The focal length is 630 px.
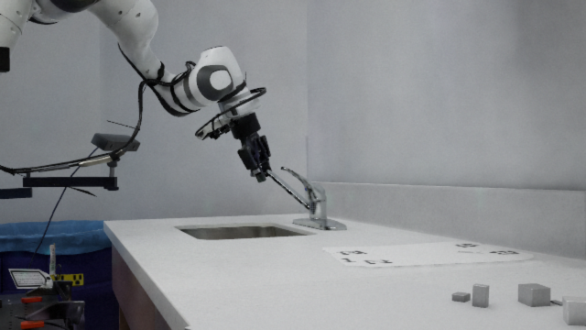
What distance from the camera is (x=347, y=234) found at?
52.82 inches

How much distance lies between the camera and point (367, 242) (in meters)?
1.185

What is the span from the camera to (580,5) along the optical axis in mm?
948

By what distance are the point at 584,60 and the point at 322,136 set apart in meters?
1.019

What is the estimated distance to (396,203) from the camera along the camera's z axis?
57.14 inches

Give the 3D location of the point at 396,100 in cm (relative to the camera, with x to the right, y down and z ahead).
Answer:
(24.3, -15.2, 147.8)

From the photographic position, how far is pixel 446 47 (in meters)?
1.282

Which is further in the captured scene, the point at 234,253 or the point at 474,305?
the point at 234,253

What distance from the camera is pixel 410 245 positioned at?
1.119 metres

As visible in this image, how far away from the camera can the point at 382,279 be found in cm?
78.8

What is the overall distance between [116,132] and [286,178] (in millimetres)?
721

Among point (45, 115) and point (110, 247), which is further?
point (45, 115)

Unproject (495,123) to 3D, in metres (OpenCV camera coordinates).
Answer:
(0.368, -0.076, 1.137)

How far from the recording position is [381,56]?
5.066 feet

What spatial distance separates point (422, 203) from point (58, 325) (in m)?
0.761

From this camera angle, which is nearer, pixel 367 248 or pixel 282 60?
pixel 367 248

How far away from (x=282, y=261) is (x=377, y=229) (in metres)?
0.531
